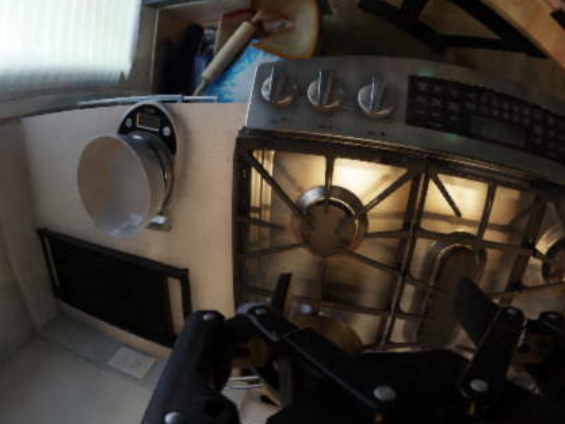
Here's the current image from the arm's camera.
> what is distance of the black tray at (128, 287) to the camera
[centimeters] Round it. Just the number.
66
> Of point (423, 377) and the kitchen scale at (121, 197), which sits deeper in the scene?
kitchen scale at (121, 197)
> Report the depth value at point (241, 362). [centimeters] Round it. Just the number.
10
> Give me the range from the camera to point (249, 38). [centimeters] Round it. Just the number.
108
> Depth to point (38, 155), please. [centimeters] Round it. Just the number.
64
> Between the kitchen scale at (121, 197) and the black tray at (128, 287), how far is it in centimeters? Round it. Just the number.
24
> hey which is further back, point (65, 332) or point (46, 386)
point (65, 332)
